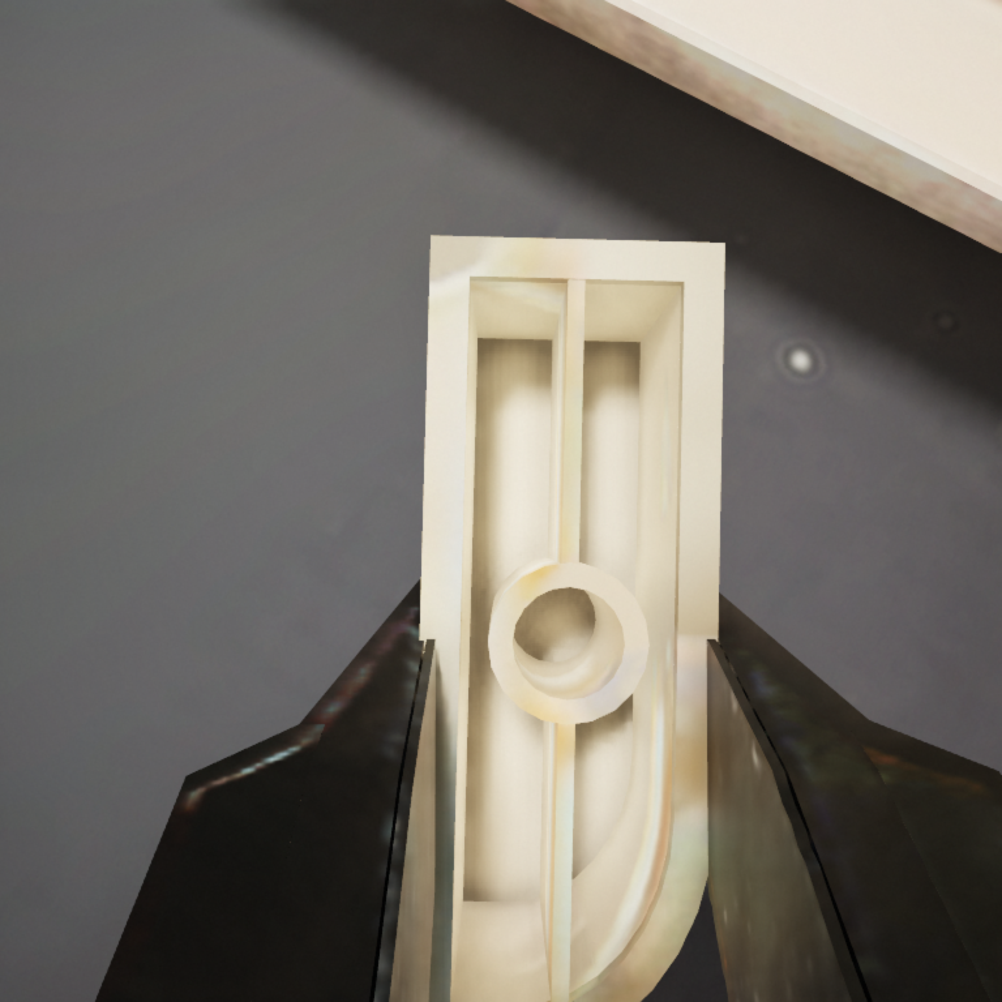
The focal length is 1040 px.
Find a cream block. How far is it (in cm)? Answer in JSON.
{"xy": [572, 726], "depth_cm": 7.2}
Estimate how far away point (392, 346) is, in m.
0.179
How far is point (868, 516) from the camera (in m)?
0.175
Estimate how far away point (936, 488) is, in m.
0.175
